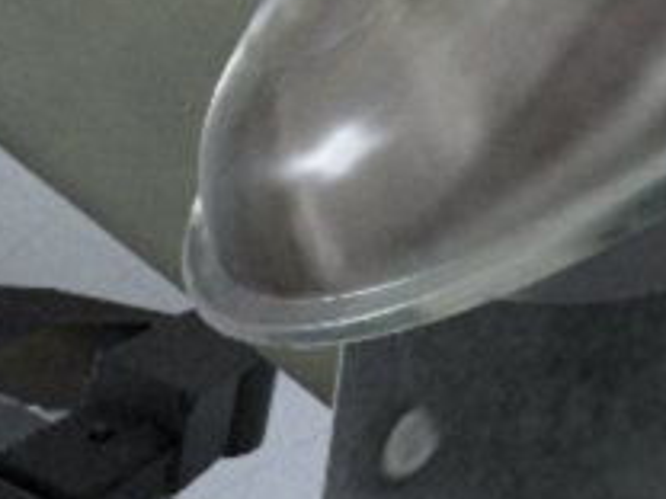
Question: I want to know how far the spot at pixel (257, 395) is from the camera. Use millimetres.
Answer: 744

Question: Which lies at the greater depth: the spot at pixel (81, 430) or the spot at pixel (632, 443)?
Answer: spot at pixel (81, 430)

Question: Looking at this photo, what's the depth of the spot at pixel (536, 238)? Use millimetres.
Answer: 130

Question: Could you work out the distance between the spot at pixel (257, 395) and the spot at pixel (632, 443)? Use millimetres.
Answer: 568

Question: Tell me which of the spot at pixel (494, 471) and the spot at pixel (469, 183) sits nearer to the lens.
Answer: spot at pixel (469, 183)

